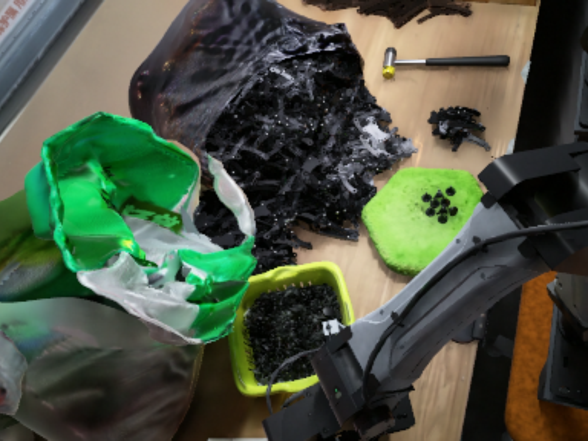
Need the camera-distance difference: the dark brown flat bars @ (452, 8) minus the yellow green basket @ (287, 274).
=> 26.5 centimetres, approximately.
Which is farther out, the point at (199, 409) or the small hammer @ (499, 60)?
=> The small hammer @ (499, 60) sits farther back.
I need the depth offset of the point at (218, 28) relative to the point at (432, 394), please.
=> Just about 19.1 centimetres.
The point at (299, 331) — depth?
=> Close to 84.4 centimetres.
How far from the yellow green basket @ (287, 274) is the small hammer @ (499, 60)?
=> Approximately 55.3 centimetres.
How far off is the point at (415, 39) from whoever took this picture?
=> That's 112.9 centimetres.
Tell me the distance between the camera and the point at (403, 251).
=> Somewhere near 87.1 centimetres.
